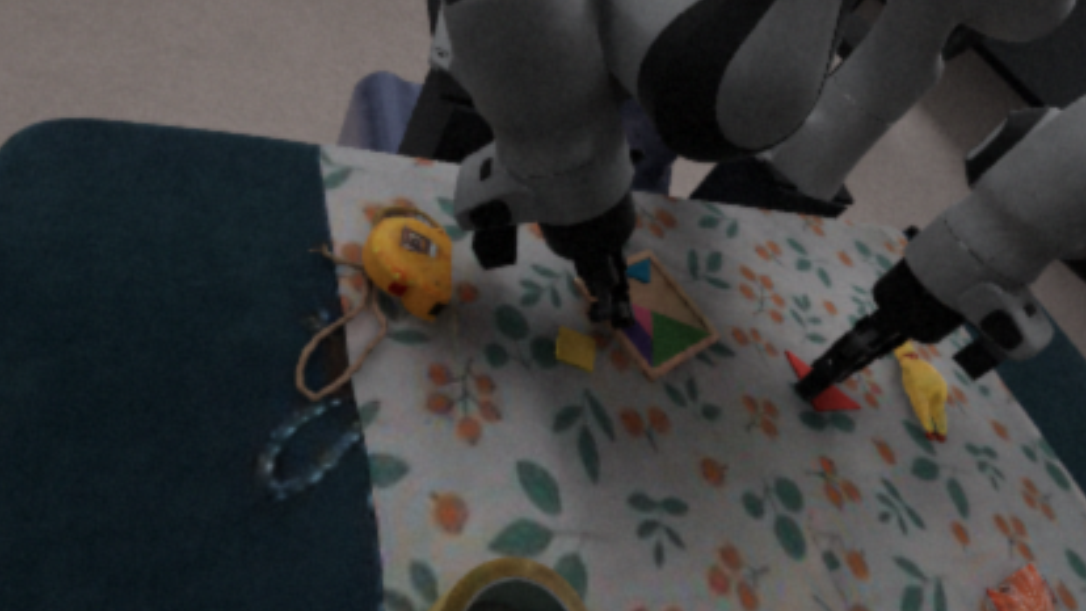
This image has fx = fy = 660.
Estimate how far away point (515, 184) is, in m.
0.443
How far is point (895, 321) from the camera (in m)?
0.584
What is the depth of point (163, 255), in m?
0.464
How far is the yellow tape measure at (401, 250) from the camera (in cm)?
50.8
